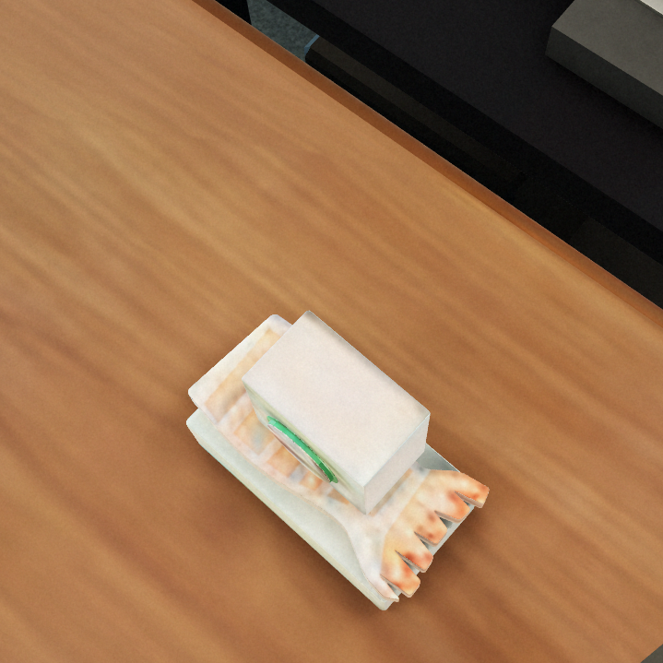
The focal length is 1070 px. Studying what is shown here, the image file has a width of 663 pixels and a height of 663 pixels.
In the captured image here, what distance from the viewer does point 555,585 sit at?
0.897 ft

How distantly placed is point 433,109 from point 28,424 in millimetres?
199

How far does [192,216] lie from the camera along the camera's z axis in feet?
1.029

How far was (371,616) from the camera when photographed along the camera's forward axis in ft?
0.895

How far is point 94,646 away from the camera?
0.273 meters

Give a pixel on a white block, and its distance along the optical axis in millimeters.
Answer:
(324, 431), 224 millimeters

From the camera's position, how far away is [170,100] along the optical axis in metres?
0.328

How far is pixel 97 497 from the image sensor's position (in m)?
0.286

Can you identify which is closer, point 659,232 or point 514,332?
point 514,332

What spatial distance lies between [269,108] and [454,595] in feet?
0.503

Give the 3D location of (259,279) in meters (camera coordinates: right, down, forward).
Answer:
(-0.021, -0.015, 0.306)

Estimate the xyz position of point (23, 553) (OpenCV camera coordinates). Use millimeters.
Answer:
(-82, 59, 282)

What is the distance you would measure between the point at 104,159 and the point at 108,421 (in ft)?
0.270

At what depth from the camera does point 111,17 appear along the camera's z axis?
0.339 metres

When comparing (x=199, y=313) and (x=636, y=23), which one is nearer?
(x=199, y=313)

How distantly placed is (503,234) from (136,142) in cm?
11.4

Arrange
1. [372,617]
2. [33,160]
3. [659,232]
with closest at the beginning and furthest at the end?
[372,617], [33,160], [659,232]

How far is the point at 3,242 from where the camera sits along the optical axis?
0.314 metres
